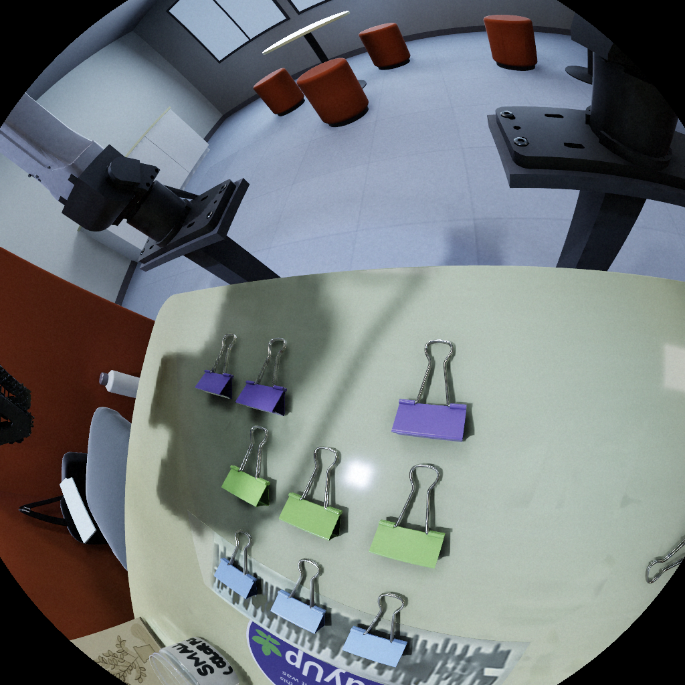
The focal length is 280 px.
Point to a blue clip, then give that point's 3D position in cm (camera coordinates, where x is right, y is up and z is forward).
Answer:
(358, 635), at (0.9, -16.1, 9.1)

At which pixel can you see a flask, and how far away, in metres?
(124, 382), 0.698 metres

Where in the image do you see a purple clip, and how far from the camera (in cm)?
(435,422), 11.5 cm

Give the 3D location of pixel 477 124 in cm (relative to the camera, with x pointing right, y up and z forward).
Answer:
(74.0, 118.9, 106.6)

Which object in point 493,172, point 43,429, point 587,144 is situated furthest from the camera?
point 493,172

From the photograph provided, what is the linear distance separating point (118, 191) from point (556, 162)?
363 millimetres

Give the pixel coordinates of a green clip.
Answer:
(314,525)

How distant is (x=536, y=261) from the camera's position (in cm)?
78.2

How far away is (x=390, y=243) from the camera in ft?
3.503

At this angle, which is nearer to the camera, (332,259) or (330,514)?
(330,514)

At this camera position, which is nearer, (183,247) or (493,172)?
(183,247)

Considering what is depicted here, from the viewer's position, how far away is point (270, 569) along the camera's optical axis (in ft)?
0.434

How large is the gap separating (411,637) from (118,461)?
53.9 cm

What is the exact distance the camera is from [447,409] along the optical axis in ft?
0.386

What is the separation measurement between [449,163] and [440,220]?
1.254 ft

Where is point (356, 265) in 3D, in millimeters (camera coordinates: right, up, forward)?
(56, 316, 1110)

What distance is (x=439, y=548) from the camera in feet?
0.314

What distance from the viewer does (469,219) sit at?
943 mm

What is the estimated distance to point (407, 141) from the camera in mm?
1233

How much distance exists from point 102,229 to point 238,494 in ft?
1.032

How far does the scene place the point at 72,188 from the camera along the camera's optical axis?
150 mm
